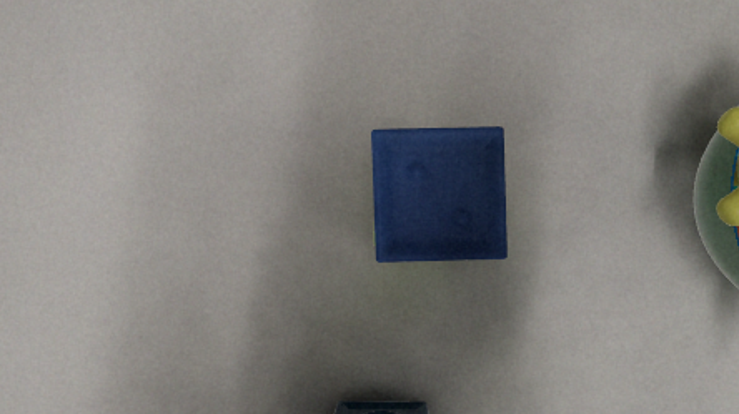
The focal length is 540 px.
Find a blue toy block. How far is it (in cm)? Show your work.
Position in the image: (465, 187)
Edges: (437, 128), (441, 260)
Size in the image = √((441 - 437)² + (260 - 128)²) = 132 px
Physical size ≈ 5.3 cm
Distance from the camera = focal length · physical size / size in the image = 540 · 5.3 / 132 = 21.7 cm
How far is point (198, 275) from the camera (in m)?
0.322
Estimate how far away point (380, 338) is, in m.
0.326
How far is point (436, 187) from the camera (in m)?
0.218
